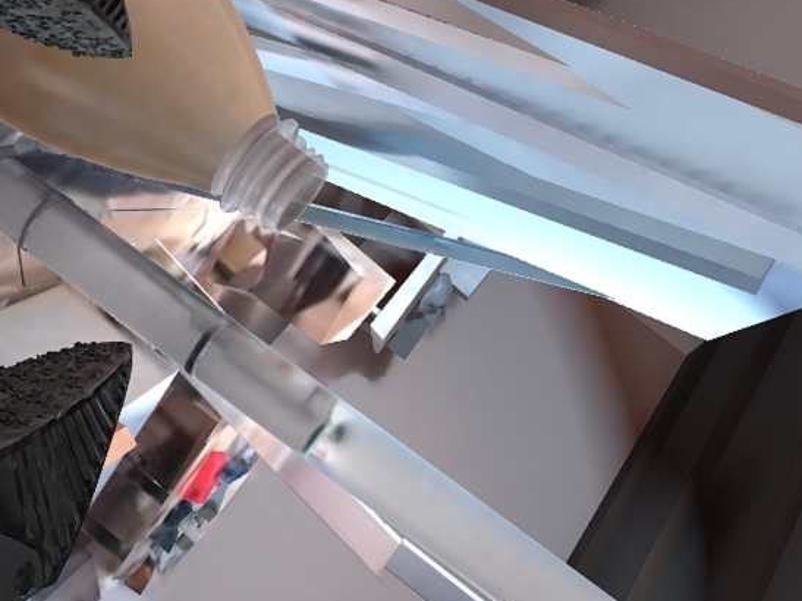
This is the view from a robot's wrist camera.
(1) Find the gripper displacement, left-right and up-down in the camera view, that aligns it with the spot at 13,66. [cm] Digits only. Positive means right and down.
Solution: [-8, -4]
(2) How much space is there between your fingertips and the spot at 217,56? [cm] Digits only.
Solution: 13
(3) In gripper-forward terms, how far away is the spot at 13,66 from the tips? [cm] Digits only.
Solution: 9
